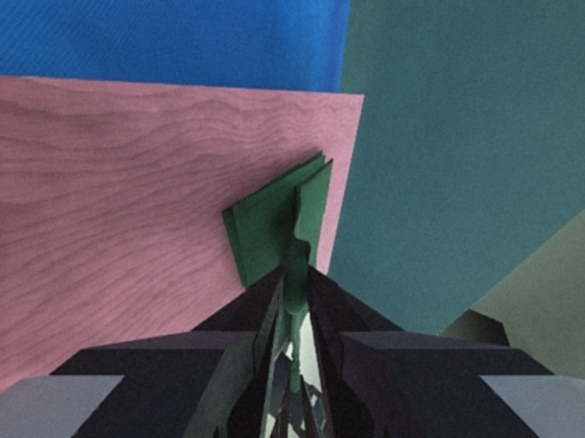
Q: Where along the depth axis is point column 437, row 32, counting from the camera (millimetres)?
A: 298
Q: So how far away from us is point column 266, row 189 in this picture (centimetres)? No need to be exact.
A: 11
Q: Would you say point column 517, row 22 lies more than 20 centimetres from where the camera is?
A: Yes
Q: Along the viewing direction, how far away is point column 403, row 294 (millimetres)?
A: 601
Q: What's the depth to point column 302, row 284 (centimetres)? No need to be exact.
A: 9
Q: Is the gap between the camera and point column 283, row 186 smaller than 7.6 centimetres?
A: No
